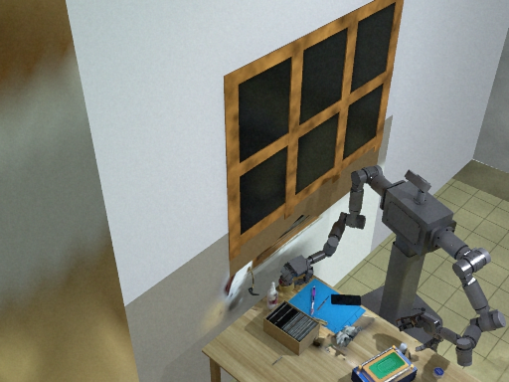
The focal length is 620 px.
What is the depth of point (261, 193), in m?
3.211
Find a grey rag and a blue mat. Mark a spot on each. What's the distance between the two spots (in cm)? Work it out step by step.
Grey rag: at (344, 335), depth ~ 312.8 cm
Blue mat: at (325, 313), depth ~ 329.2 cm
Offset in the image plane ~ 10.9 cm
Depth offset = 329.2 - 312.8 = 16.4 cm
Distance = sqrt(offset in the image plane**2 + depth offset**2) = sqrt(10.9**2 + 16.4**2) = 19.7 cm
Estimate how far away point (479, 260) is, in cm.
291.8
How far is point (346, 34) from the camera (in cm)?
316.4
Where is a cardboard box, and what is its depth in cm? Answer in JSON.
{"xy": [310, 336], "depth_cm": 309.4}
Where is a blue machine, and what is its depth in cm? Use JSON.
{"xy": [362, 371], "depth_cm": 291.3}
